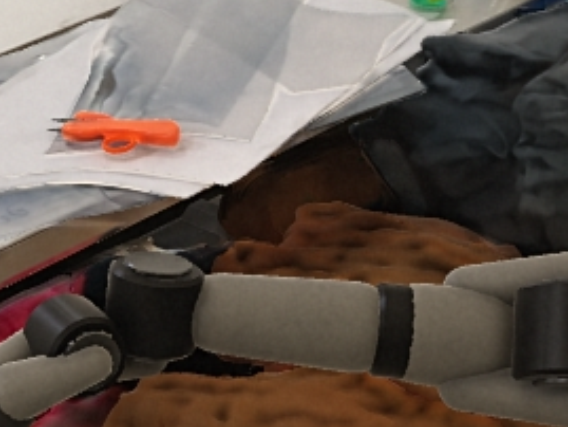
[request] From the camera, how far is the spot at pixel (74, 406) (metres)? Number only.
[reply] 1.76
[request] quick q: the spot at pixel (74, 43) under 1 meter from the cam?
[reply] No
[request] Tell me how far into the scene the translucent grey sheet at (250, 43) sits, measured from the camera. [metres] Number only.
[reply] 1.85
